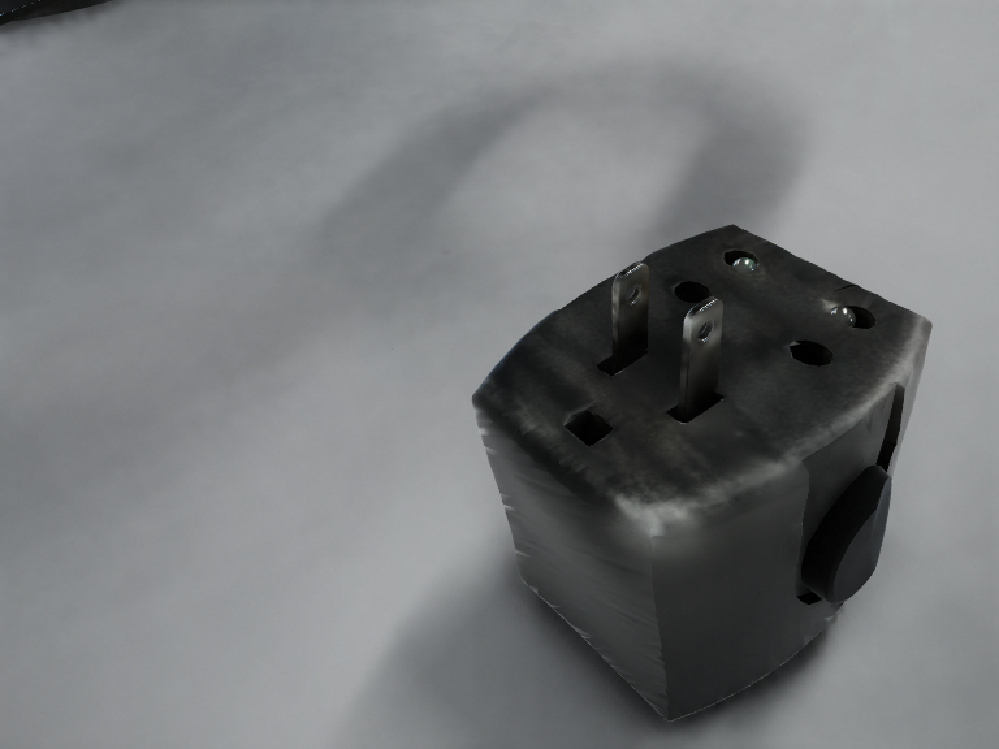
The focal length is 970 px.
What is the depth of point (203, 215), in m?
0.29
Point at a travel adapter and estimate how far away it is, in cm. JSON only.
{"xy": [643, 445], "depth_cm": 13.2}
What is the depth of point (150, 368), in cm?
23.7
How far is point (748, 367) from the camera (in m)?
0.14
